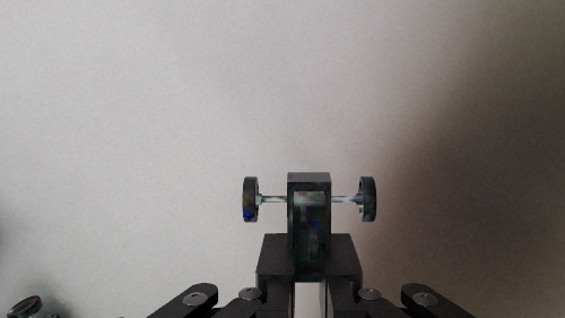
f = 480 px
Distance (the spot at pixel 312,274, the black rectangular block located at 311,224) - 11 millimeters.
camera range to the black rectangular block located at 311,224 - 110 millimeters.
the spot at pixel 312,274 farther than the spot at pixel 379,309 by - 23 millimeters.
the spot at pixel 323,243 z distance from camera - 111 millimeters.
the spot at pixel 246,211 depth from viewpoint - 103 millimeters.
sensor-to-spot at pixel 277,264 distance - 101 millimeters.
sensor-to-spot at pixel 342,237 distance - 115 millimeters.
